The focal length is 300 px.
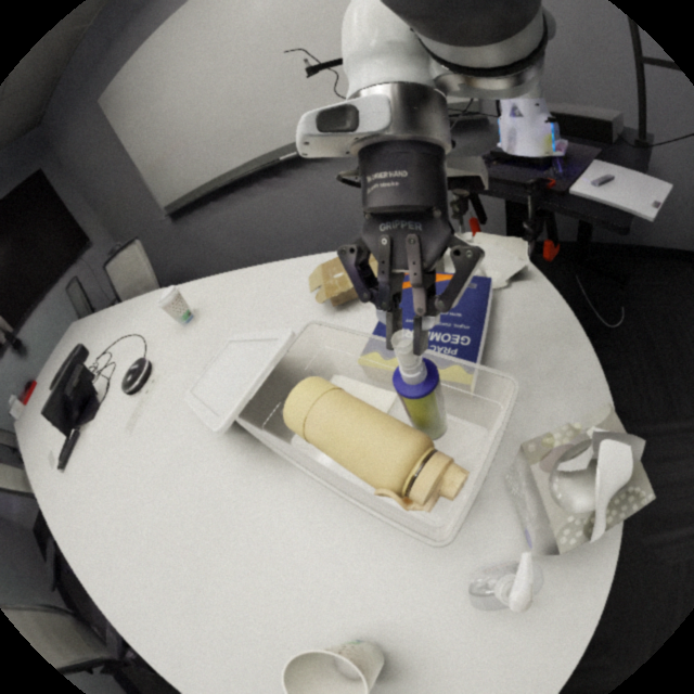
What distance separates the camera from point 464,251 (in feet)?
0.674

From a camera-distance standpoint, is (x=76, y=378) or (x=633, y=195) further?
(x=76, y=378)

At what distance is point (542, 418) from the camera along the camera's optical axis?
1.160ft

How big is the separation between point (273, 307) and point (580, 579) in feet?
2.686

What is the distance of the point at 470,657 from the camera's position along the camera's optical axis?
0.189m

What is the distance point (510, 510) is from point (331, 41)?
5.881 ft

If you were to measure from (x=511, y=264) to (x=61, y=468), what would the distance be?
1.477 metres

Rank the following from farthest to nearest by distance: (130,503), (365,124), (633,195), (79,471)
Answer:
1. (79,471)
2. (130,503)
3. (633,195)
4. (365,124)

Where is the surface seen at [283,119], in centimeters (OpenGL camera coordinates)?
(-35.3, 126.4, -130.6)

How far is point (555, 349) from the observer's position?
1.339ft

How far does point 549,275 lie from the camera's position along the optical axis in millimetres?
1406

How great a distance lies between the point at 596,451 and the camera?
181 mm

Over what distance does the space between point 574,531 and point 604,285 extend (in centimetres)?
170.7

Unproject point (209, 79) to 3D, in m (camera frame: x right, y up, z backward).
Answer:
(-0.798, 1.556, -1.115)

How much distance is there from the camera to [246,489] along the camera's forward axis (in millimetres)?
443

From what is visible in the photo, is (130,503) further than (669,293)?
No

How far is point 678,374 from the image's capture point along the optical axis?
29.87 inches
